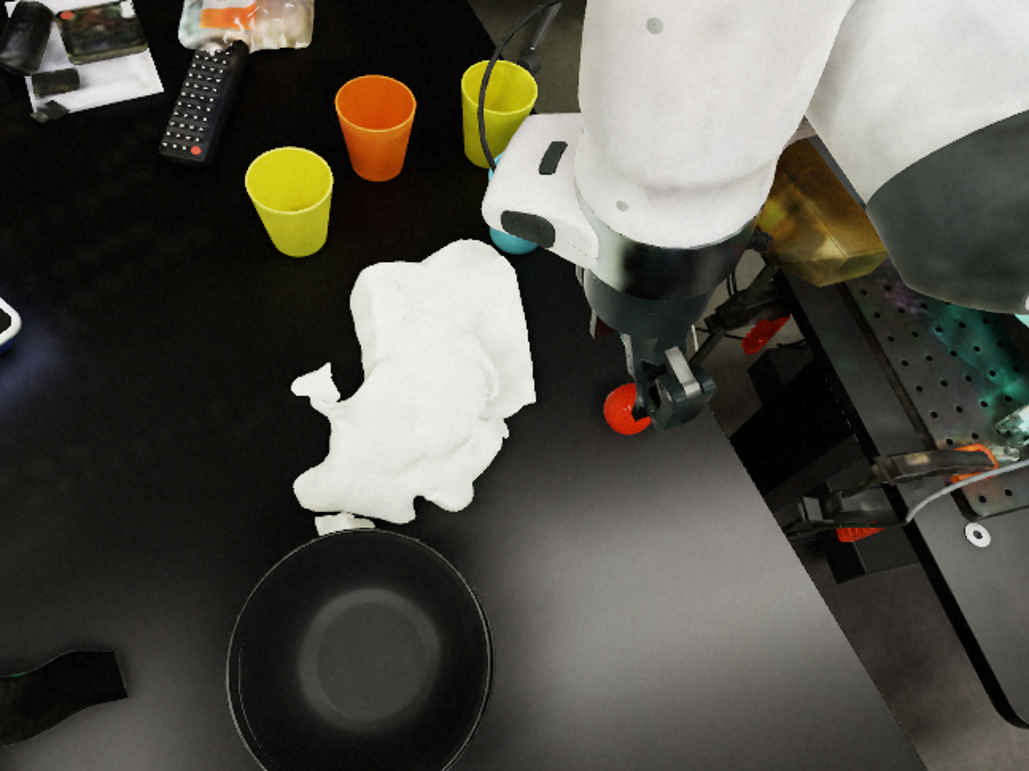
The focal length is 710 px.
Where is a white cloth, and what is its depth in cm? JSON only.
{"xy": [436, 342], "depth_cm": 64.8}
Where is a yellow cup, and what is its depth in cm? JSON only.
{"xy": [280, 174], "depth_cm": 68.9}
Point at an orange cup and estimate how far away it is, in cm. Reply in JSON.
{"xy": [369, 107], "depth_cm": 74.8}
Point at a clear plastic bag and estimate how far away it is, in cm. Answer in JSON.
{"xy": [255, 3], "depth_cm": 81.3}
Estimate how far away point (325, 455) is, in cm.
62.8
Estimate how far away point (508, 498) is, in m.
0.627
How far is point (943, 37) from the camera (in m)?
0.226
